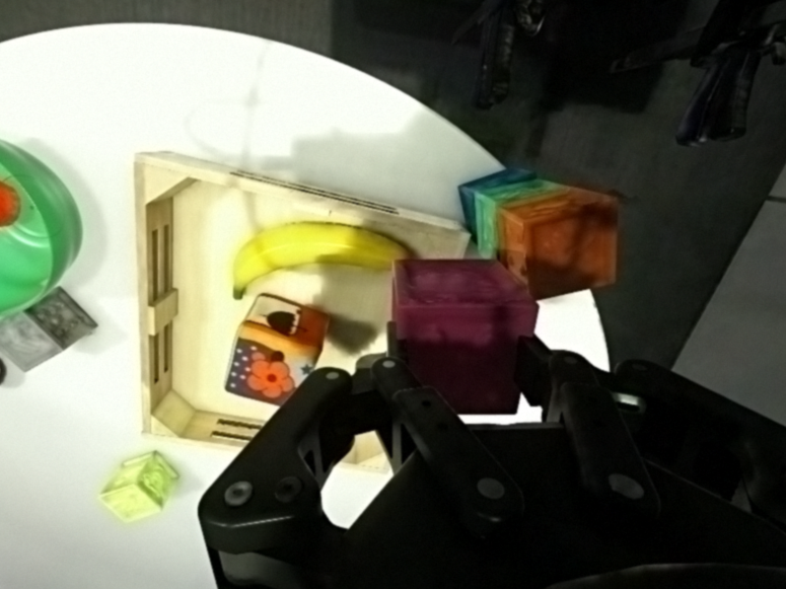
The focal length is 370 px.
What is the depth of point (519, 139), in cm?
101.7
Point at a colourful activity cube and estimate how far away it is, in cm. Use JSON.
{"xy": [290, 347], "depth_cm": 33.0}
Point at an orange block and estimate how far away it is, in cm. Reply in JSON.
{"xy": [568, 245], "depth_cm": 22.0}
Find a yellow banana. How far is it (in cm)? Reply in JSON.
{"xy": [278, 251], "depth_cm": 33.6}
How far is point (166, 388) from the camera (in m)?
0.42
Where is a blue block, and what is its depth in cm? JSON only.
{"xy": [507, 173], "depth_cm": 34.5}
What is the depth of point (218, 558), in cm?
7.9
